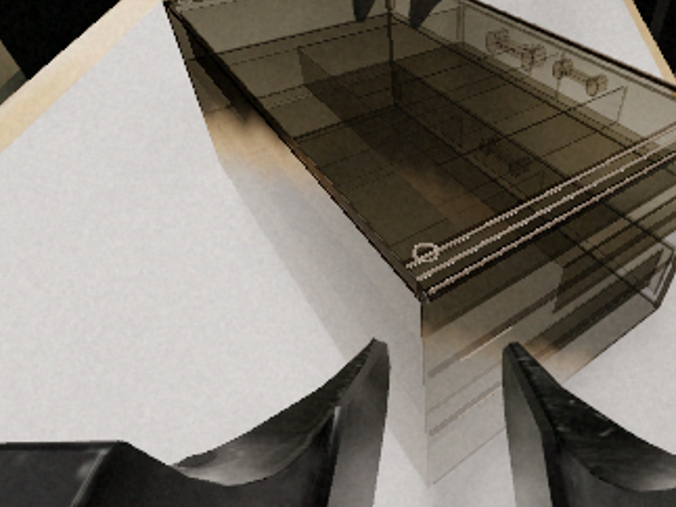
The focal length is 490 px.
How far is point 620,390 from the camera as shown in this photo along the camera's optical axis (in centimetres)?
21.8

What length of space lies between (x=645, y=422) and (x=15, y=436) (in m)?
0.283

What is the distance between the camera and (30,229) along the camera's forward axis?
0.354 meters

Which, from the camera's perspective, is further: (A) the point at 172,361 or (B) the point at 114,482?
(A) the point at 172,361

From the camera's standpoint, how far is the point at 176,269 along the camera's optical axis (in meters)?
0.314

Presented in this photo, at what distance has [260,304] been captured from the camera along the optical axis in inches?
11.31

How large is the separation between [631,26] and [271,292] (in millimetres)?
435

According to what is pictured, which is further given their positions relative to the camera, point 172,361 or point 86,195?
point 86,195

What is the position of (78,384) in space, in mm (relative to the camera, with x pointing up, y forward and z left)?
(-59, 277, 115)

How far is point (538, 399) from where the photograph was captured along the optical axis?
0.093 metres

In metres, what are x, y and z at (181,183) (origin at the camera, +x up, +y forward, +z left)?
(0.051, 0.362, 0.097)

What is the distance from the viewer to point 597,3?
1.507ft

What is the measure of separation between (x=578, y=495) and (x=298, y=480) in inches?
1.58

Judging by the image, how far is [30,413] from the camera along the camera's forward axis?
0.273 meters

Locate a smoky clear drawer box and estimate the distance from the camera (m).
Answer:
[398,231], 0.121 m

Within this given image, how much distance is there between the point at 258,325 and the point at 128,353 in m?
0.063

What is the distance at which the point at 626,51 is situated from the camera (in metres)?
0.394

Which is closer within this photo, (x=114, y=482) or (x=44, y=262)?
(x=114, y=482)
